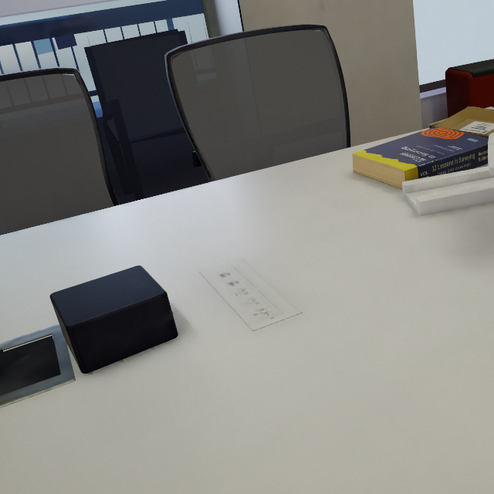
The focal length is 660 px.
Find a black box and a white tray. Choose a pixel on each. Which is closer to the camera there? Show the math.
Black box: at (116, 323), depth ~ 79.4 cm
White tray: at (461, 195), depth ~ 111.9 cm
Compare the depths: 79.4 < 111.9
Answer: black box
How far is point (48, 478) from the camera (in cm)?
63.0
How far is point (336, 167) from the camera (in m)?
1.441
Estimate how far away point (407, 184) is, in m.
1.197
